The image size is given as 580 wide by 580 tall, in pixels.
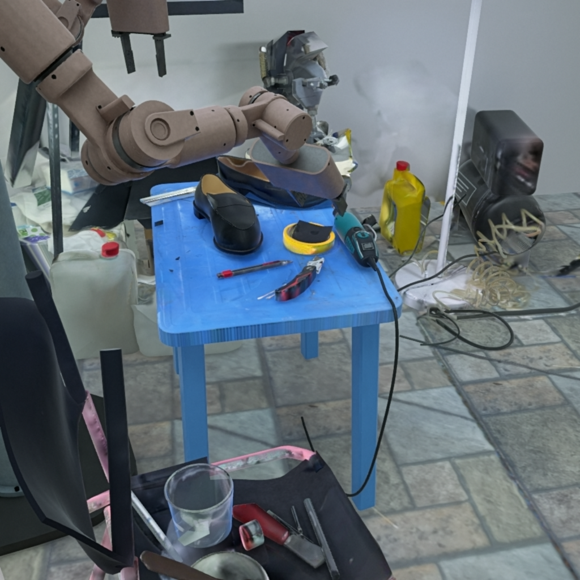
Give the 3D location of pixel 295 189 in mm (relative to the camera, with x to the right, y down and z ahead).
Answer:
(10, -181, 1196)

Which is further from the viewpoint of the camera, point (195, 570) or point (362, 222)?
point (362, 222)

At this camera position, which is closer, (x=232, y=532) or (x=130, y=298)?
(x=232, y=532)

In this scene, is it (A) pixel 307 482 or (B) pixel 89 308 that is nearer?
(A) pixel 307 482

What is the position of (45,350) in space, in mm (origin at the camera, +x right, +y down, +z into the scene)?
(-312, 77, 847)

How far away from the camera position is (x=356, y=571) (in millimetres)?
901

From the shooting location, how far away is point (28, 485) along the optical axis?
639 millimetres

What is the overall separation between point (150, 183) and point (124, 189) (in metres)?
0.21

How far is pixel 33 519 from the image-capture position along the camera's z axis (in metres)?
1.33

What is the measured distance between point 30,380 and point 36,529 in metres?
0.66

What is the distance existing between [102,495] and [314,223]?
2.140ft

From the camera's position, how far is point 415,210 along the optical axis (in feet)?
7.37

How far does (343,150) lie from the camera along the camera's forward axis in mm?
1868

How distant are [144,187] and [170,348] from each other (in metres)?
0.49

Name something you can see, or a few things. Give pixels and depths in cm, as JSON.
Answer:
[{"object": "folding utility knife", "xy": [314, 266], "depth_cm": 118.3}, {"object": "yellow tape roll", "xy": [308, 248], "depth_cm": 126.2}, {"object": "clear cup", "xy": [209, 515], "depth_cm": 90.1}, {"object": "black shoe", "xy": [230, 213], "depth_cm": 128.9}]

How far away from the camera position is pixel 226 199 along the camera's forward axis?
131.0cm

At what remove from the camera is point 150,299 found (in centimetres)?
179.0

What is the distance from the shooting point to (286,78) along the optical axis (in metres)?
1.92
